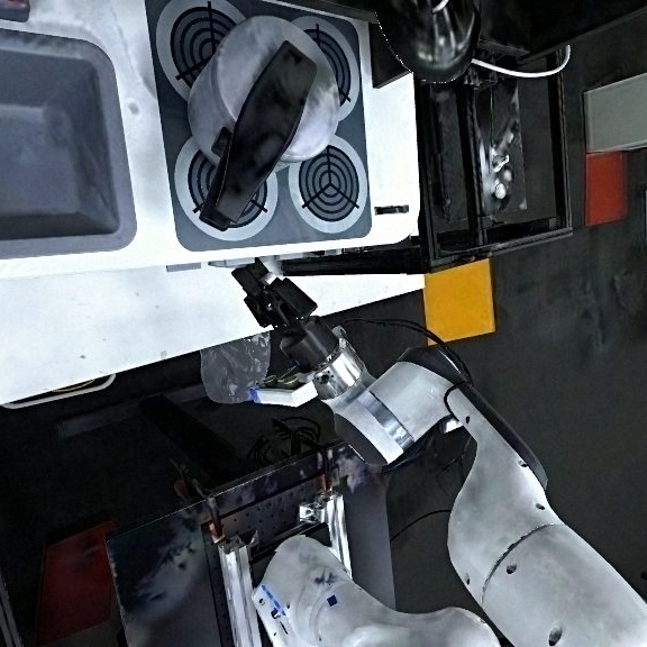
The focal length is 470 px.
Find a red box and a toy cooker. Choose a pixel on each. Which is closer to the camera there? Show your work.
Red box: at (74, 550), depth ≈ 163.0 cm
Toy cooker: at (279, 64), depth ≈ 40.2 cm
Comparison: 40.2 < 163.0
Closer to the camera: toy cooker
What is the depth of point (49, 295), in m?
0.872
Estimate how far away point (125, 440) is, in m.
1.783
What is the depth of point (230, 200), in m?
0.392
